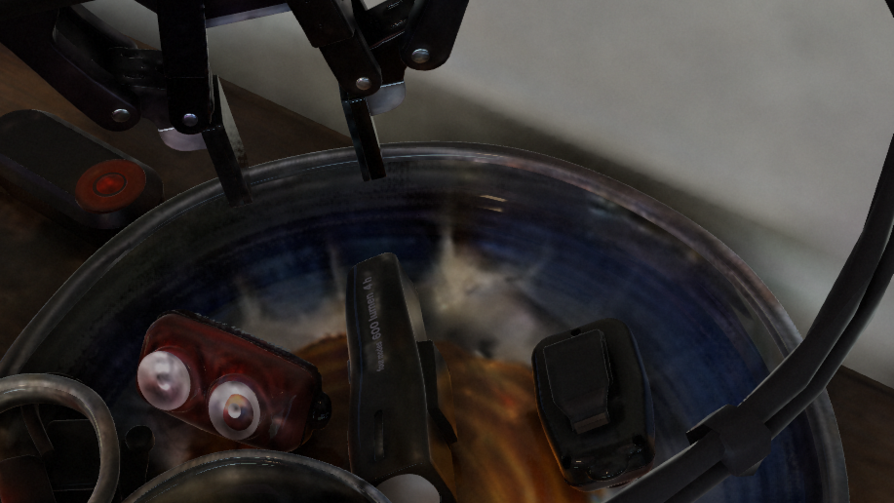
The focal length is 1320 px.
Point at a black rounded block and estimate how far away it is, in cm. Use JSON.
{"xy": [97, 209], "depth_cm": 52.0}
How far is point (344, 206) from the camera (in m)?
0.499
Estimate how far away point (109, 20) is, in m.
0.637
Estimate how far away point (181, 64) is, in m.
0.347
